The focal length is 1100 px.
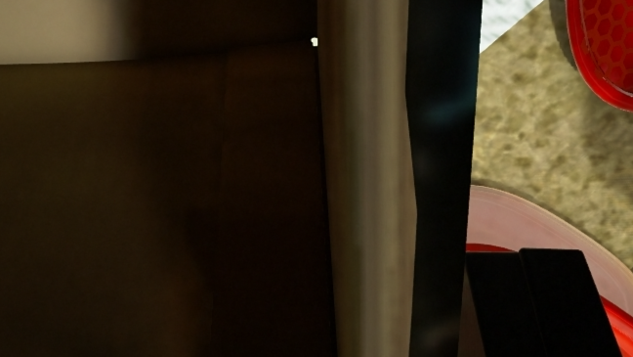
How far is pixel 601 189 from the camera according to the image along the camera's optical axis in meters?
0.497

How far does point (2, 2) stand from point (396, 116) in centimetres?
34.2

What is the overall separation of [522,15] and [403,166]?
0.346 m

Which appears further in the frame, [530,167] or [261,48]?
[530,167]

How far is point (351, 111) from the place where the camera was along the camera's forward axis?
0.222m

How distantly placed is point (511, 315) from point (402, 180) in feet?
0.057

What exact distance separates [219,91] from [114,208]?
7.5cm

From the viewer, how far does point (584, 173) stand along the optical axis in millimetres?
492

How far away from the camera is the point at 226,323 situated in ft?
1.049

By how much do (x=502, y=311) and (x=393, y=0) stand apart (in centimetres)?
3.4

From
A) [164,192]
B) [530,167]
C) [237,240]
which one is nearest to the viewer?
[237,240]

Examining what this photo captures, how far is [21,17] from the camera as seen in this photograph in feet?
1.413

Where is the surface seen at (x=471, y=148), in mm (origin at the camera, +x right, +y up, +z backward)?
(12, 2, -85)

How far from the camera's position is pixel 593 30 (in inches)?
16.57

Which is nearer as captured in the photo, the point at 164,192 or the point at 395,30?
the point at 395,30

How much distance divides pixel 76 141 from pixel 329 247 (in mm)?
112

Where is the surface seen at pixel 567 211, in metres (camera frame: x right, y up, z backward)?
(0.116, -0.015, -0.506)

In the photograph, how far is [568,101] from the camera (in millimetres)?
468

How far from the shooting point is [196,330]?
321 mm

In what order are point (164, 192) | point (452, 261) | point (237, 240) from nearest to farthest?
point (452, 261) → point (237, 240) → point (164, 192)

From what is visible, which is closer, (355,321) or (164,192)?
(355,321)

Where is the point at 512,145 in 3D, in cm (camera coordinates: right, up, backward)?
(8.7, 1.5, -48.3)

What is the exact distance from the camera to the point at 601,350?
10.3 cm
